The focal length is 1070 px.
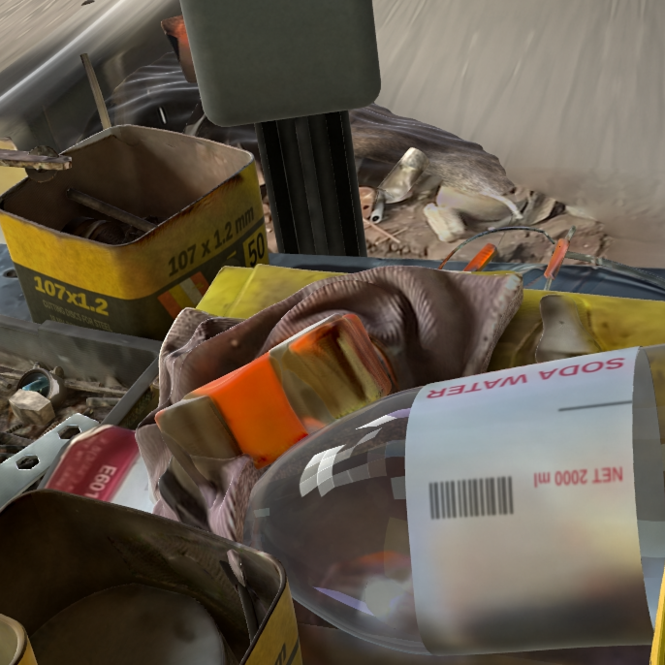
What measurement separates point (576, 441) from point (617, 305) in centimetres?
17.7

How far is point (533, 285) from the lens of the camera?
71.5 cm

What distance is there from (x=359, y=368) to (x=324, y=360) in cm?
1.5

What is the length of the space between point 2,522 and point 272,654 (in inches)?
5.21

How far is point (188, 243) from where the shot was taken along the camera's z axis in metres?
0.650

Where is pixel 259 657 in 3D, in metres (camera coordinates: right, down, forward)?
(-0.026, 0.115, 0.379)

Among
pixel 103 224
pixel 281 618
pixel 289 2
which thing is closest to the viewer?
pixel 281 618

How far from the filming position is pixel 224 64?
96.1cm

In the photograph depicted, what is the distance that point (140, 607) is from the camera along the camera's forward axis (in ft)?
1.500

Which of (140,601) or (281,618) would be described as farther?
(140,601)

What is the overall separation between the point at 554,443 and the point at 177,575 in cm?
17.5

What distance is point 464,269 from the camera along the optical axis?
685 mm

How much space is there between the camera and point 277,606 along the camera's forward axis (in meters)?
0.390

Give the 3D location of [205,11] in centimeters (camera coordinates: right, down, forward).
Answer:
(-11.2, -28.1, 93.2)

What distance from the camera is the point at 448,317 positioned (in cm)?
51.0

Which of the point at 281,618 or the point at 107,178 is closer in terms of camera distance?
the point at 281,618

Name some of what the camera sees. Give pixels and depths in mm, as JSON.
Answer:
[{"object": "orange cylinder", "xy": [292, 381], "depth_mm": 433}]

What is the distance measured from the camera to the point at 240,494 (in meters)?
0.436
